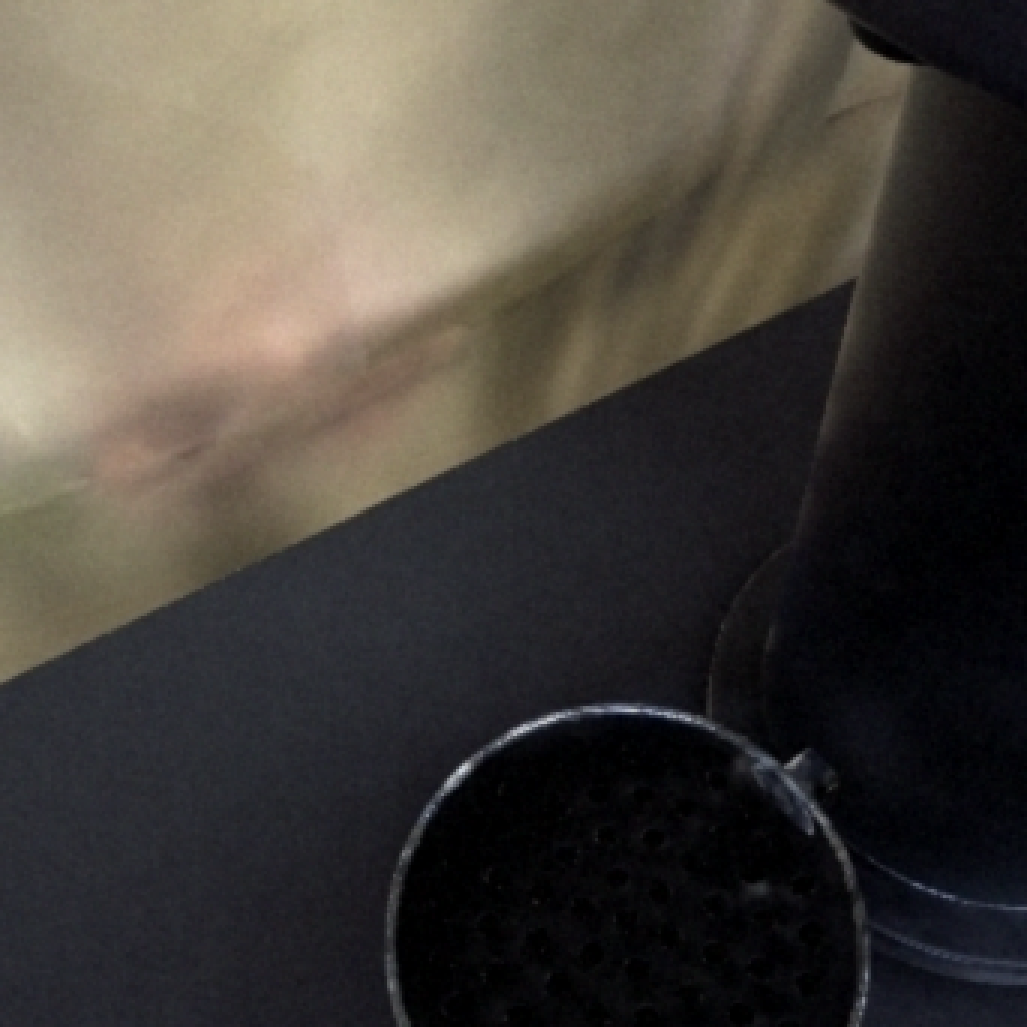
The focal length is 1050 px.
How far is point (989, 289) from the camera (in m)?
0.12
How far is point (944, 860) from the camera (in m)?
0.21
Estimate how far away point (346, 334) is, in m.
0.39
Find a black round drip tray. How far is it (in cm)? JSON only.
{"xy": [722, 959], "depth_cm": 19.8}
